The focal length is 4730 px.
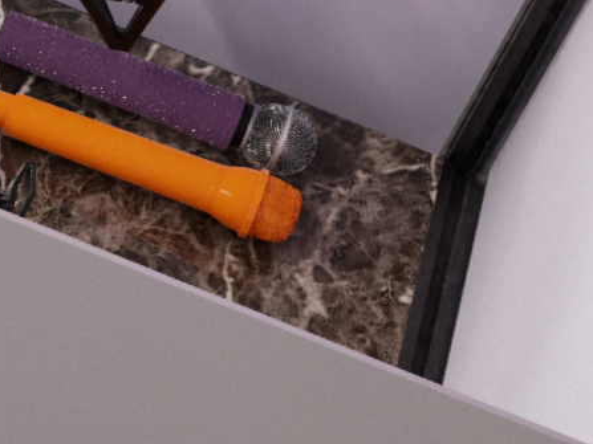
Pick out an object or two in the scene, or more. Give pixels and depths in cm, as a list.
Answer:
- purple glittery microphone (287, 141): 336.7 cm
- orange microphone (121, 154): 331.2 cm

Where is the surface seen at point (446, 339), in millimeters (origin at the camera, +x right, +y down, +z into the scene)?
(107, 84, 3385)

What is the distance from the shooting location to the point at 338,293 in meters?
3.344

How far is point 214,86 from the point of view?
11.084 ft

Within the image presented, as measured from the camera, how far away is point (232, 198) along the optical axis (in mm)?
3314

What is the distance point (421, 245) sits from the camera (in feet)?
11.177

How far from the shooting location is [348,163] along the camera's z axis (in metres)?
3.437

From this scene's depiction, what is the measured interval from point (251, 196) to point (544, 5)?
0.264m

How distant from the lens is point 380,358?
3.315m

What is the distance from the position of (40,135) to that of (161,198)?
0.327 feet

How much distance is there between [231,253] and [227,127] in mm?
96

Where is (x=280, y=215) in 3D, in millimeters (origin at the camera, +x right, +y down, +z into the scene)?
(-11, -5, 3317)

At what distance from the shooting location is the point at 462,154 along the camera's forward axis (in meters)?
3.505

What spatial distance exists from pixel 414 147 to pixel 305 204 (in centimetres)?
12.2

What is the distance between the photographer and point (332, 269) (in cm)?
335.7
